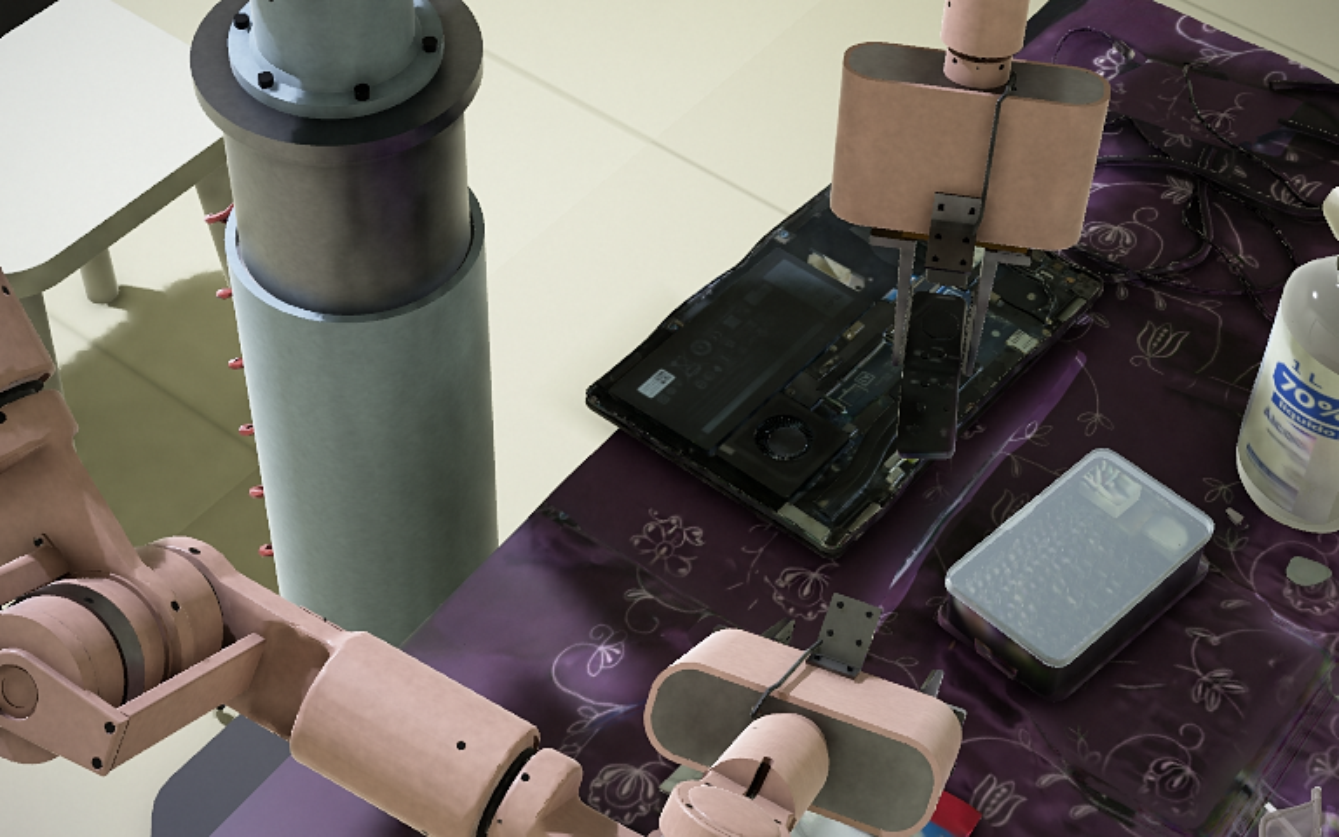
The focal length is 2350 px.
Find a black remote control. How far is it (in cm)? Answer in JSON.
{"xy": [942, 339], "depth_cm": 144.8}
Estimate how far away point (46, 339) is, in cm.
219.9
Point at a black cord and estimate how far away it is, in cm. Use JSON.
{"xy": [1306, 211], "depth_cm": 171.9}
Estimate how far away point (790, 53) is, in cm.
302.2
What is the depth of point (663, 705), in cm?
117.5
